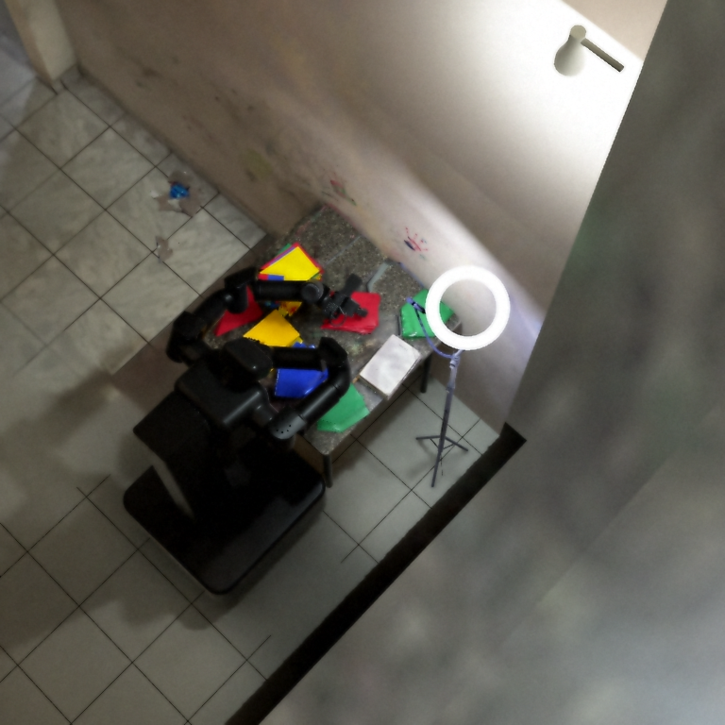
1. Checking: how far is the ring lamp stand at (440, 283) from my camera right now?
3.67 meters.
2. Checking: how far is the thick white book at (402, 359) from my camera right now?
4.11 meters.
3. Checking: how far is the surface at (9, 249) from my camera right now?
5.14 meters.
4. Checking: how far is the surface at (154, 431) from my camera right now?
3.44 meters.
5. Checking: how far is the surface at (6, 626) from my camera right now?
4.53 meters.
